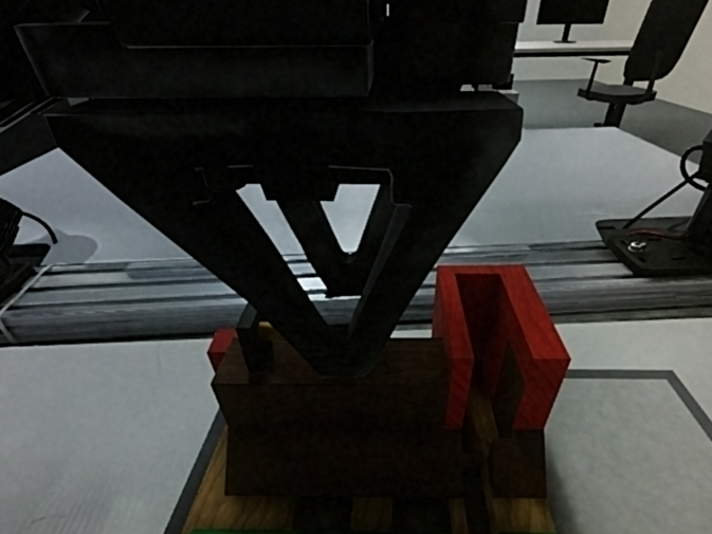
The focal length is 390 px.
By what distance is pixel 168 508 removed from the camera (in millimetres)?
216

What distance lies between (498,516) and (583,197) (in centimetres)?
52.8

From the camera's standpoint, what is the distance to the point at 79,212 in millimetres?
566

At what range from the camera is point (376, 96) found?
67mm

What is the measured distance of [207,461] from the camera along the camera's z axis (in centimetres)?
15.8

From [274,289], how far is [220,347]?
0.097 meters

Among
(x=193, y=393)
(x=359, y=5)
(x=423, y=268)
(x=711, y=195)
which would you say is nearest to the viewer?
(x=359, y=5)

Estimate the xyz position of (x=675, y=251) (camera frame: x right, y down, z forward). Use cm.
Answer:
(33.1, -1.5, 38.1)

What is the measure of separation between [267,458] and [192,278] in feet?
0.997

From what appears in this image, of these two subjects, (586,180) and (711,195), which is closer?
(711,195)

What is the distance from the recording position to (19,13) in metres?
0.089

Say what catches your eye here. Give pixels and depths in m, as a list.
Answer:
- dark brown block [422,412]: 0.128 m

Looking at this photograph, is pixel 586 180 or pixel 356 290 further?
pixel 586 180

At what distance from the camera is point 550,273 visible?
1.237 feet

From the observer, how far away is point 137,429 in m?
0.266

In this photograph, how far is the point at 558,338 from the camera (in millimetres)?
119

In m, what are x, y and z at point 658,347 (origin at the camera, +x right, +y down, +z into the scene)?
(0.252, 0.067, 0.298)

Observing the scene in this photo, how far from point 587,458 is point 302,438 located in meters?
0.116
